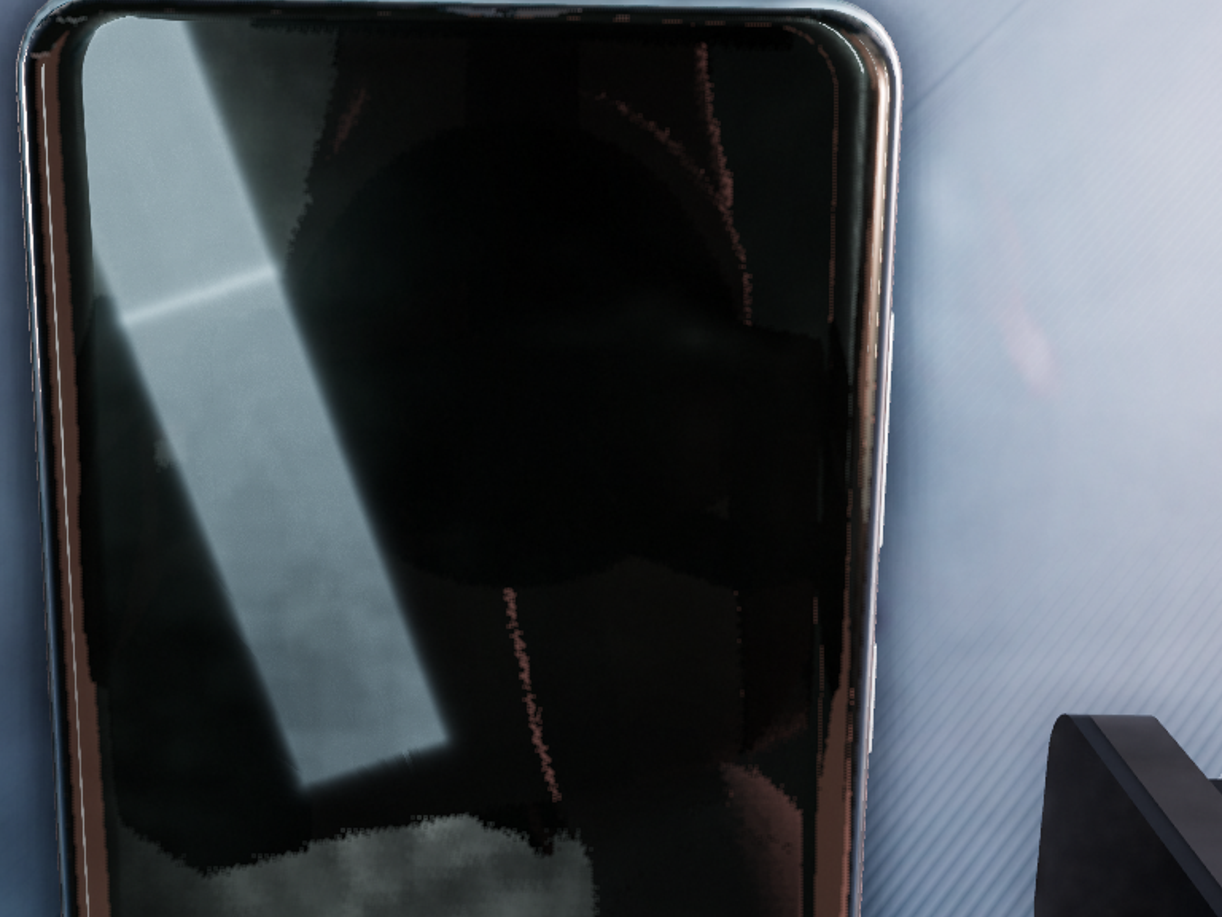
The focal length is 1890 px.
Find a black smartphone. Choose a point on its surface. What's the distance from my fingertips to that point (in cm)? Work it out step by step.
Where the fingertips would meet: pixel (500, 788), depth ~ 15.2 cm
Black smartphone: pixel (618, 249), depth ~ 16.1 cm
Forward = object depth - fingertip depth = 16.1 - 15.2 = 0.9 cm
Right of the fingertips ~ 0.9 cm
Down from the fingertips ~ -4.4 cm
Straight-line distance = sqrt(forward**2 + right**2 + down**2) = sqrt(0.9**2 + 0.9**2 + (-4.4)**2) = 4.6 cm
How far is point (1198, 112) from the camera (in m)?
0.170
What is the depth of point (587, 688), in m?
0.170
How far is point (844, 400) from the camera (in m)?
0.165
